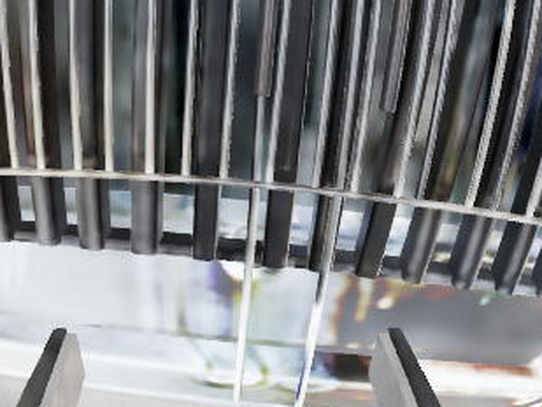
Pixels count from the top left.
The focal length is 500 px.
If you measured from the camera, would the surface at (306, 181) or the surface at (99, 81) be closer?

the surface at (99, 81)

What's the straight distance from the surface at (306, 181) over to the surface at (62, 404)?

approx. 0.171 metres

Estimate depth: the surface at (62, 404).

approx. 0.115 metres

